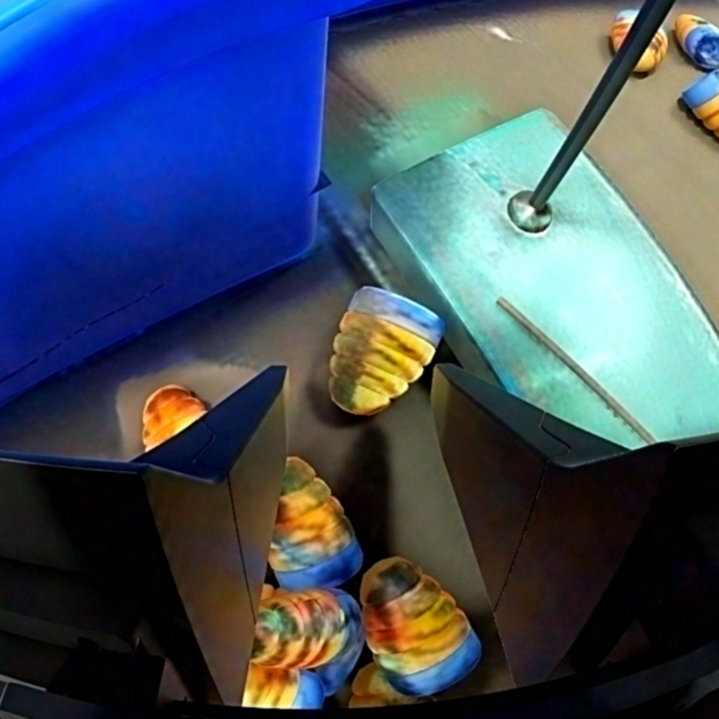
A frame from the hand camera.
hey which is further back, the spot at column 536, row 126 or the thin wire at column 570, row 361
spot at column 536, row 126

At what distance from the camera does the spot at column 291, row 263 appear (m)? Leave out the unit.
0.149

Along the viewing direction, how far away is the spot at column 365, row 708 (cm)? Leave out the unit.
4.1

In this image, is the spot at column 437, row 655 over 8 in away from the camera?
Nope.

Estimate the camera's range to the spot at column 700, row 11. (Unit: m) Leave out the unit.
0.186

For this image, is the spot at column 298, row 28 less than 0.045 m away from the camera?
Nope.

